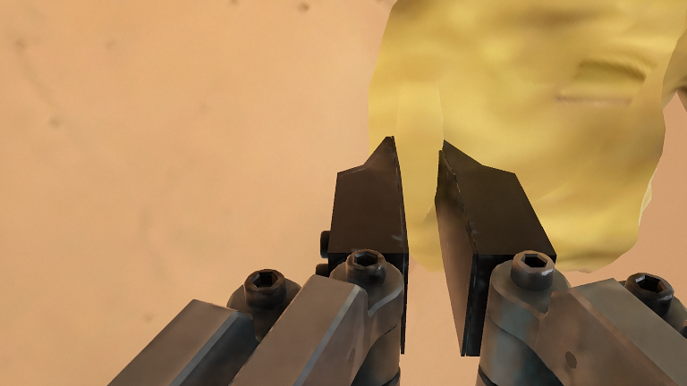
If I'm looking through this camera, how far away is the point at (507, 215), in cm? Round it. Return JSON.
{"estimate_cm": 9}

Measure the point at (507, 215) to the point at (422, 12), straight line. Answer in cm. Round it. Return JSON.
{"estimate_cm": 7}

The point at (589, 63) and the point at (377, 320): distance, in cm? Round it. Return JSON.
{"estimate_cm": 11}

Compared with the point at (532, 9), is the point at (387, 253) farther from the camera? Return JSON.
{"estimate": false}

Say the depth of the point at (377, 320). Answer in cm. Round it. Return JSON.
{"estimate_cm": 7}

